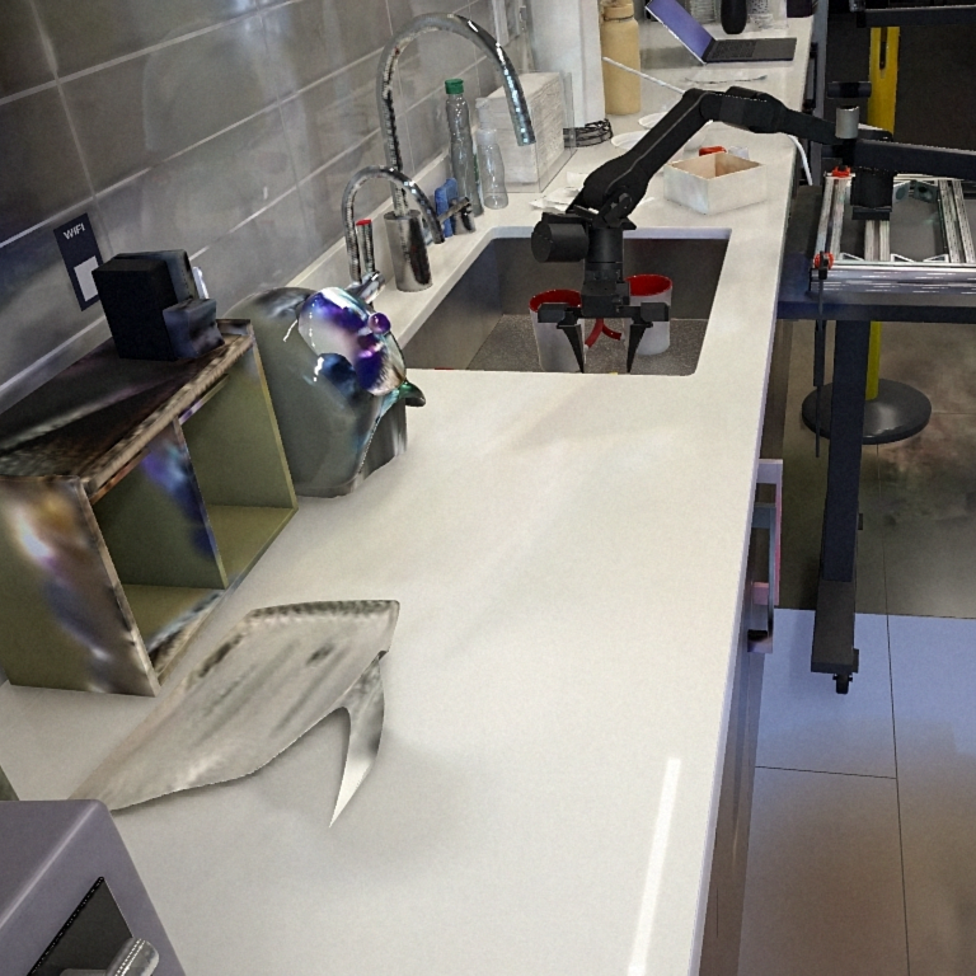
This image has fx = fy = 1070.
The black box @ (162, 322) measures 0.08 m across.
distance from the black box @ (162, 322) to the gray sheet @ (248, 669) is roughly 0.30 m
Of the two, the laptop and the rack, the farther is the laptop.
